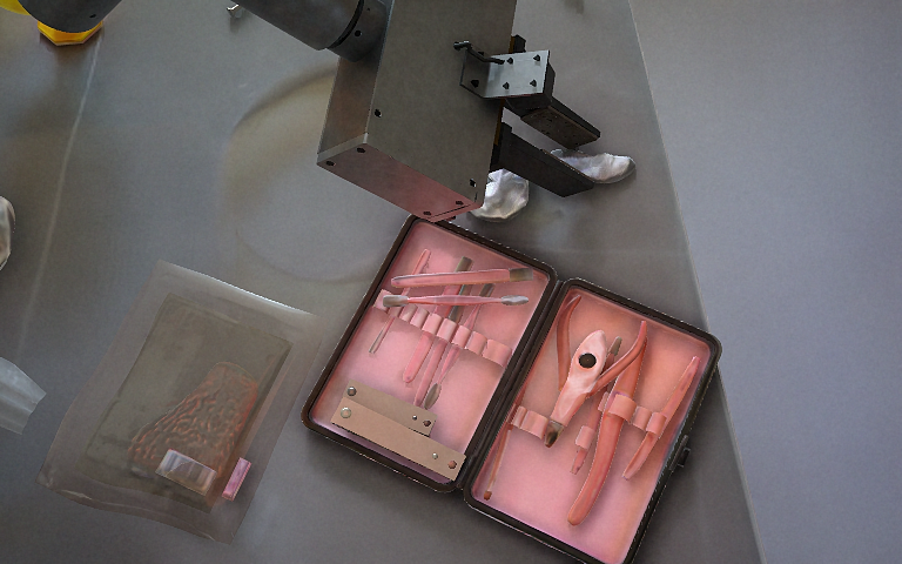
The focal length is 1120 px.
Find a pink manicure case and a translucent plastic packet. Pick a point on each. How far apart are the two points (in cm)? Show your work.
Pink manicure case: pixel (520, 346), depth ≈ 65.5 cm
Translucent plastic packet: pixel (200, 434), depth ≈ 64.6 cm
Gap in the image plane ≈ 19.3 cm
Depth gap = 65.5 − 64.6 = 0.9 cm
Total distance = √(gap in the image plane² + depth gap²) = √(19.3² + 0.9²) = 19.3 cm
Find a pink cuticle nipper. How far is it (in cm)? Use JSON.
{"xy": [573, 387], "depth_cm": 64.6}
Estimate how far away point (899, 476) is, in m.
1.072
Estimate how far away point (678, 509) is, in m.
0.627
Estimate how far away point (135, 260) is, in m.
0.701
